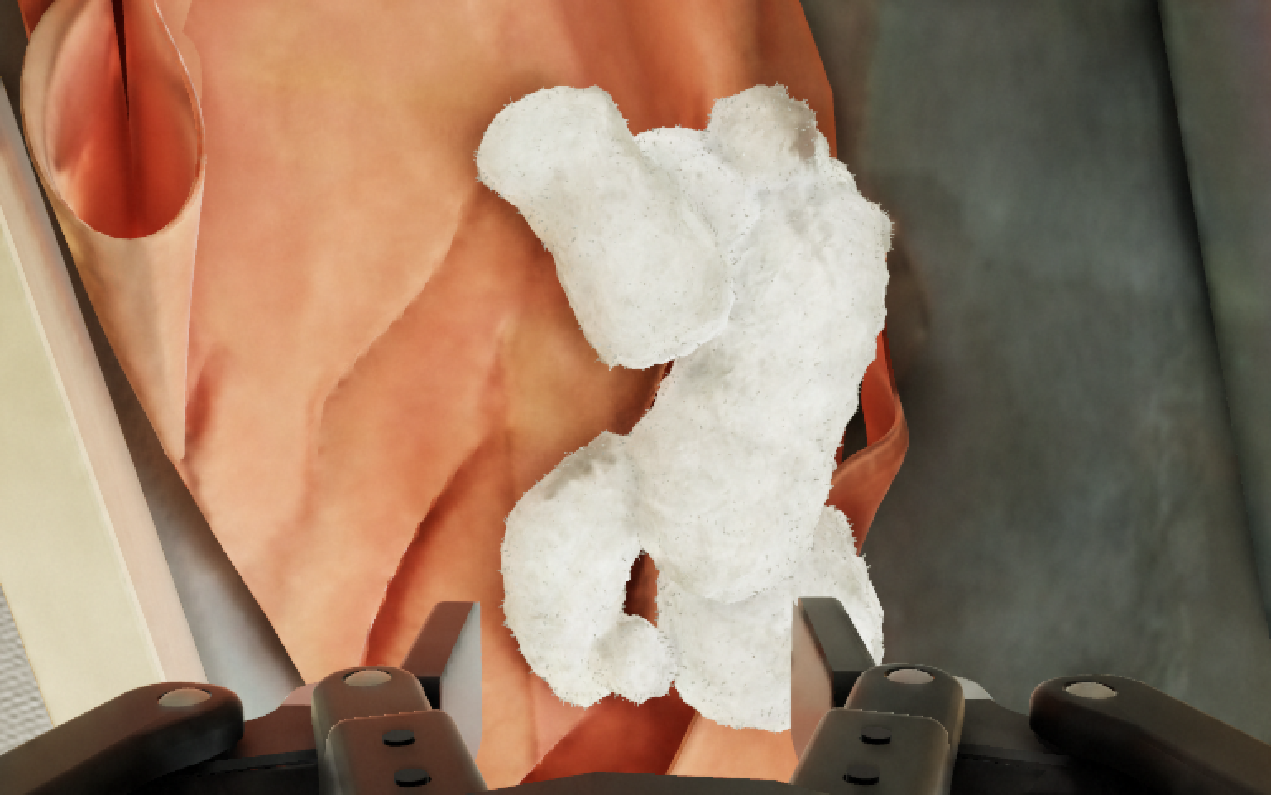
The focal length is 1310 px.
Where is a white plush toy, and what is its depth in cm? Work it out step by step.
Pixel: (762, 209)
Edge pixels: (683, 129), (691, 705)
Size in the image = √((691 − 683)² + (705 − 129)²) = 576 px
Physical size ≈ 15.8 cm
Distance from the camera = focal length × physical size / size in the image = 1310 × 15.8 / 576 = 35.9 cm
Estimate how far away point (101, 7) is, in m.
0.288
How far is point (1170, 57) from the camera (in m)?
0.501
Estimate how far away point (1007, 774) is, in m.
0.136
